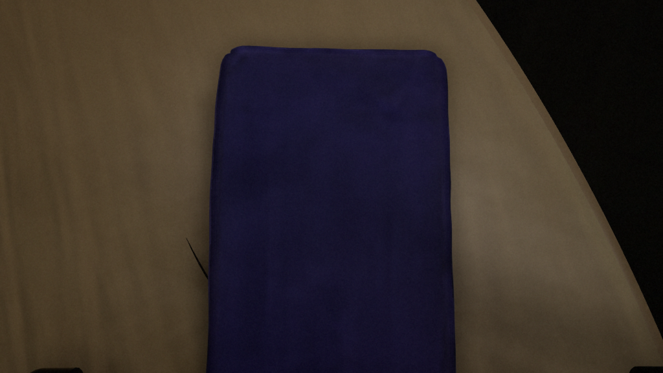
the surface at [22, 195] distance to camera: 0.136 m
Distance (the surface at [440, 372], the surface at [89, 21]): 0.126 m
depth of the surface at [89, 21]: 0.143 m
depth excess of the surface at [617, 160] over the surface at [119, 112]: 0.741 m
